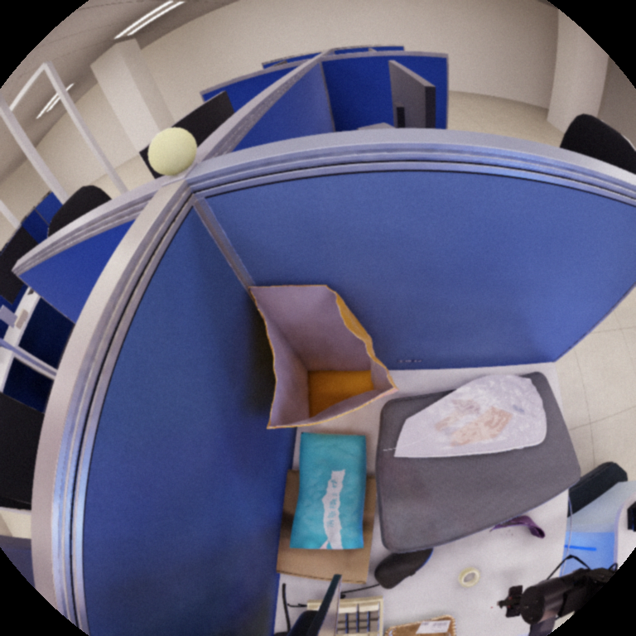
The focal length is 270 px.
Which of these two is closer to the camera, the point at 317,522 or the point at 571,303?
the point at 571,303

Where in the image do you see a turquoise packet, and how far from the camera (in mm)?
[335,527], 341 mm

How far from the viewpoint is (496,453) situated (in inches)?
13.44

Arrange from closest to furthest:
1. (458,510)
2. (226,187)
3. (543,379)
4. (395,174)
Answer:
(395,174) → (226,187) → (458,510) → (543,379)

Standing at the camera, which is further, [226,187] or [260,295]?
[260,295]

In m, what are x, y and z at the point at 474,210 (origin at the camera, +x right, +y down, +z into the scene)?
(0.139, -0.095, 0.198)

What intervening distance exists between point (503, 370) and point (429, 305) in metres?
0.321

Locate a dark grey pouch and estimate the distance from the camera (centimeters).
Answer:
(493,498), 29.3 centimeters

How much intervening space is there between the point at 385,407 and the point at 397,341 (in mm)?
112

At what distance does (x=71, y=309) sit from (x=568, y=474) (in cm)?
111.4

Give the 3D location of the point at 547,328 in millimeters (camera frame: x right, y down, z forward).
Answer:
(388, 17, 340)

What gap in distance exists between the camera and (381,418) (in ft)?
1.378

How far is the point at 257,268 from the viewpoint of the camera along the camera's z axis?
0.992ft

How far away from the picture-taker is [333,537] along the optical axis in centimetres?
33.4

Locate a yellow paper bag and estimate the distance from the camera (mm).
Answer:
(325, 326), 392 mm

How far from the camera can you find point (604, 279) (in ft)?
0.716

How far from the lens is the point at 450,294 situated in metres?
0.305

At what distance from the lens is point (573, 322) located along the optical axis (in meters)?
0.315

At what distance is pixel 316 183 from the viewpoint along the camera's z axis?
0.200 meters

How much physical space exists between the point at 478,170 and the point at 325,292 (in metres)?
0.215
